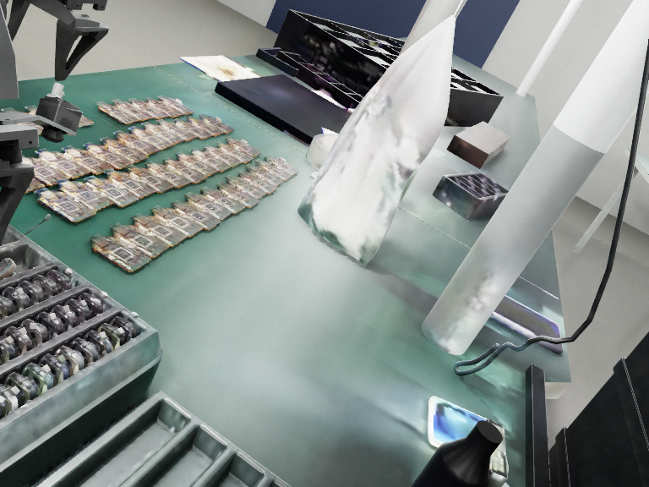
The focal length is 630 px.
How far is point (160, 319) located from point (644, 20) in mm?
558

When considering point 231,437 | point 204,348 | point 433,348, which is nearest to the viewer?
point 231,437

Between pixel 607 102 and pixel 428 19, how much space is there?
1.370 ft

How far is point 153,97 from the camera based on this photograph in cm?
110.8

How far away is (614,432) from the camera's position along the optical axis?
0.615 meters

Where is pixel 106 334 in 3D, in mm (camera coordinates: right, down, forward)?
(-171, 71, 496)

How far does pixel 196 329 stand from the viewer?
24.44 inches

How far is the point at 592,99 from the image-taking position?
0.660m

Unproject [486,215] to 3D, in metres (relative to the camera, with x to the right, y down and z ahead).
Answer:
(0.355, -0.062, 1.387)

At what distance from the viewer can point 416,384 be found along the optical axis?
0.708 m

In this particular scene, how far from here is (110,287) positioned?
2.026 ft

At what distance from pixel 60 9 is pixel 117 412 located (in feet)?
1.396

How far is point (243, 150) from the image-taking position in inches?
41.98

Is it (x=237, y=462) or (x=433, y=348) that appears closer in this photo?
(x=237, y=462)

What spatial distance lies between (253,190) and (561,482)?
0.562 m

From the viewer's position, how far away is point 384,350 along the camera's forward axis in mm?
740

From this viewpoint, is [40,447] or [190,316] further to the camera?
[190,316]
